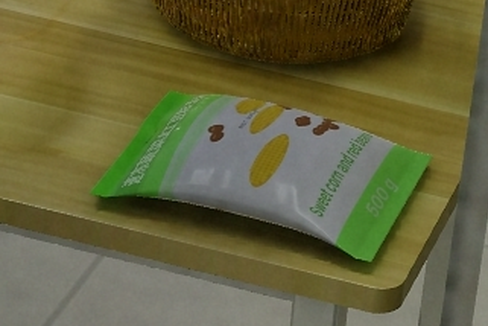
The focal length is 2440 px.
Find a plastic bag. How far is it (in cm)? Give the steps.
Position in the image: (213, 166)
Opposite edges: (135, 137), (405, 203)
Size in pixels = √((405 - 135)² + (203 - 137)²) = 278 px
Real size ≈ 21.4 cm
Depth = focal length · real size / size in pixels = 2440 · 21.4 / 278 = 187.8 cm
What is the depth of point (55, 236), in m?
1.851
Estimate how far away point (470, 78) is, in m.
2.056
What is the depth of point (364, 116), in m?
1.971
